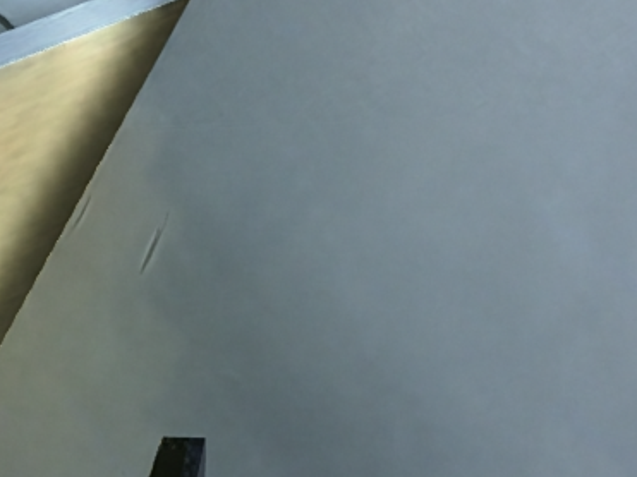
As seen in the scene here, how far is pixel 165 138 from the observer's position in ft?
1.13

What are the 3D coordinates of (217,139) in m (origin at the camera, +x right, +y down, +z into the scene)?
(-0.036, -0.035, 0.326)

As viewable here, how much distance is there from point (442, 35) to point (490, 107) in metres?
0.03

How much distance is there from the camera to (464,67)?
0.27 meters

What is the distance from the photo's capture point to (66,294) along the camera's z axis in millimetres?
360

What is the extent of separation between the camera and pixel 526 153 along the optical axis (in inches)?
9.75

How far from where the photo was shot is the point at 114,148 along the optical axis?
0.36m

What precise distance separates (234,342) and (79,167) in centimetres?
15.8

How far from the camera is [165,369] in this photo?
0.31 metres

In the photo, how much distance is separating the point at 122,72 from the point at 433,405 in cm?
23.0

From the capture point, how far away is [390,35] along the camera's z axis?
28.8cm

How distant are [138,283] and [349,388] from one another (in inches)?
4.14

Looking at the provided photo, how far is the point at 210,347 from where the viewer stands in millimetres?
303

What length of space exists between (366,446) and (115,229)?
14.4cm

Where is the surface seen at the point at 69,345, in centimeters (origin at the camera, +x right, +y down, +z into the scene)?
(-9.5, 4.1, 35.0)

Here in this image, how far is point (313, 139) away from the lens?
0.975ft

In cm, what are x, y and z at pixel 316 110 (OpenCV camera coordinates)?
(-0.1, -4.1, 29.9)
